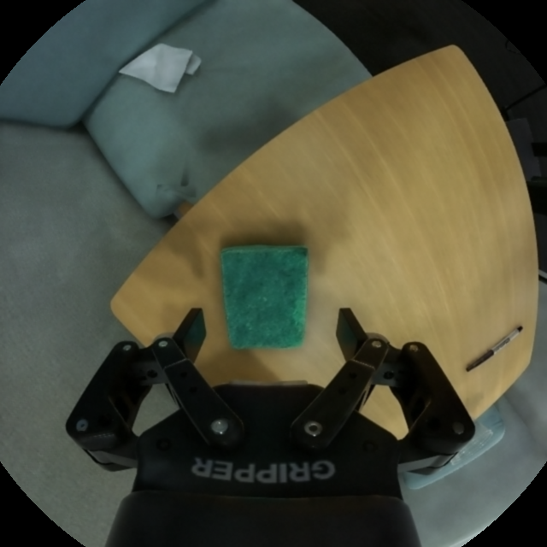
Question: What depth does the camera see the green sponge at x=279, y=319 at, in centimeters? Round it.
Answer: About 17 centimeters

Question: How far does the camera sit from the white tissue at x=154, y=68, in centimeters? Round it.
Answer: About 31 centimeters

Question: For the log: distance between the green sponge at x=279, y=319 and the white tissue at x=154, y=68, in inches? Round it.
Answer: About 22 inches

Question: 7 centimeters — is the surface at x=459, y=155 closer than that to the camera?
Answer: No

